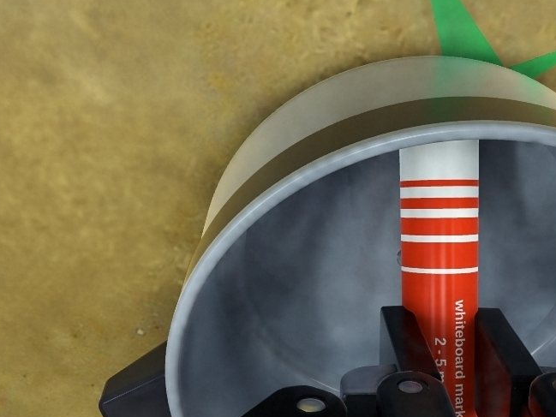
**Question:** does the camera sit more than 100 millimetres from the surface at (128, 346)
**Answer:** yes

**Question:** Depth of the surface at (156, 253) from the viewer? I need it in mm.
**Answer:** ~207 millimetres

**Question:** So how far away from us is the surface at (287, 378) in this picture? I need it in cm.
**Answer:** ~21.8 centimetres

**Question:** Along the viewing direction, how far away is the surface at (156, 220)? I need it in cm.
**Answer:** ~20.2 centimetres

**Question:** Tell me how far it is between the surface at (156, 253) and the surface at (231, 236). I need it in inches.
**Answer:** ~3.1 inches

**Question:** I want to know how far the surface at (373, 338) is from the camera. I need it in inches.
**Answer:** ~8.5 inches

